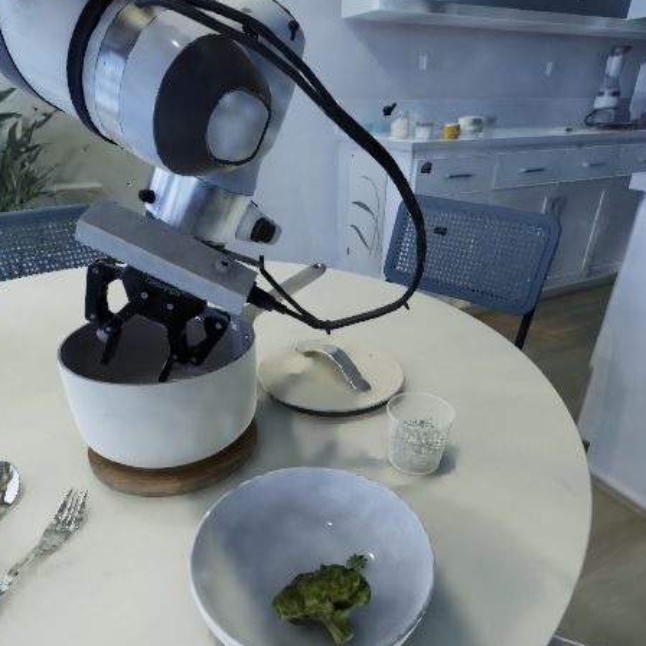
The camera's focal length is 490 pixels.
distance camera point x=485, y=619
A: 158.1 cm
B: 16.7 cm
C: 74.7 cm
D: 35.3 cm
D
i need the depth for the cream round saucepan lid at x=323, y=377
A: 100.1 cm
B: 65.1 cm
B
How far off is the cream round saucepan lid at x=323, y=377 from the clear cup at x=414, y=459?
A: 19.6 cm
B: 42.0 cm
A
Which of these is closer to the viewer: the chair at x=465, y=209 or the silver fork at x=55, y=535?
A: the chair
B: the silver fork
B
